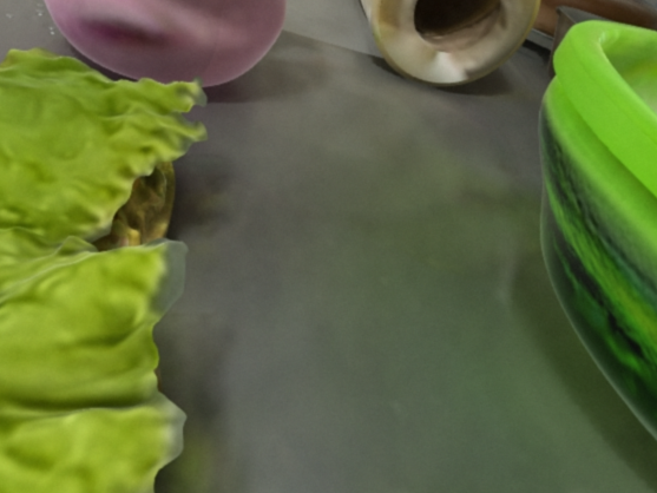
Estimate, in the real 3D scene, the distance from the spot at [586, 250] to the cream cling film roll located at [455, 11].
35.5 centimetres

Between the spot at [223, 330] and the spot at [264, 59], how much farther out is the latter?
18.4 centimetres

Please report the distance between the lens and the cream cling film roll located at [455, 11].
48.0 centimetres

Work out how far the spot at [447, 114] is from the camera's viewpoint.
42.2 centimetres

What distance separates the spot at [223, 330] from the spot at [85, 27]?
17.1 centimetres

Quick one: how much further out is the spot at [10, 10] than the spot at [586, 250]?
13.0 centimetres

